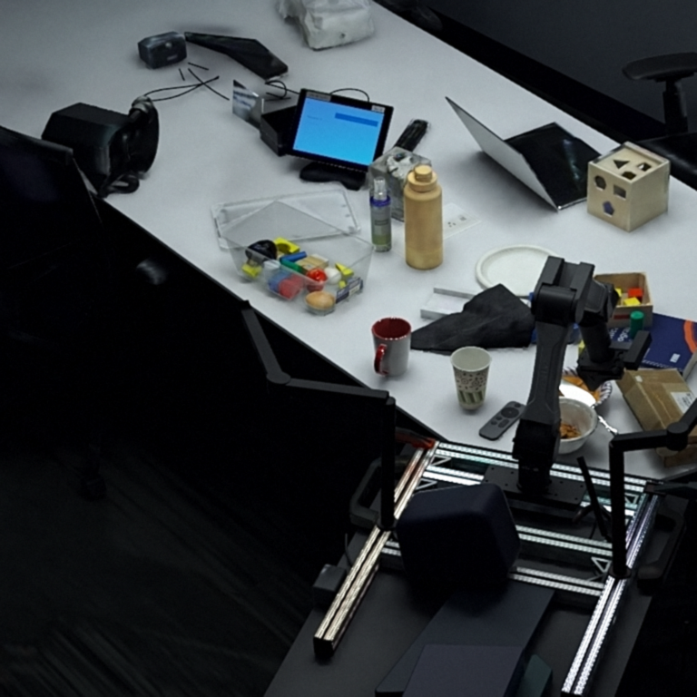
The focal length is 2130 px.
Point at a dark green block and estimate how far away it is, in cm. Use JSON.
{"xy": [530, 687], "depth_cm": 373.9}
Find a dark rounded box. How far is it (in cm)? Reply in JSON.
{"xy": [482, 535], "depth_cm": 387.6}
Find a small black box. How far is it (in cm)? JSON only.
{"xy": [168, 54], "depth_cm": 589.2}
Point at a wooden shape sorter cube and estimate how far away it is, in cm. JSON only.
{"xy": [608, 198], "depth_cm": 514.1}
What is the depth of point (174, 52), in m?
5.898
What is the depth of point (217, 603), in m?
5.247
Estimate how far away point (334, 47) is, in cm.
596.9
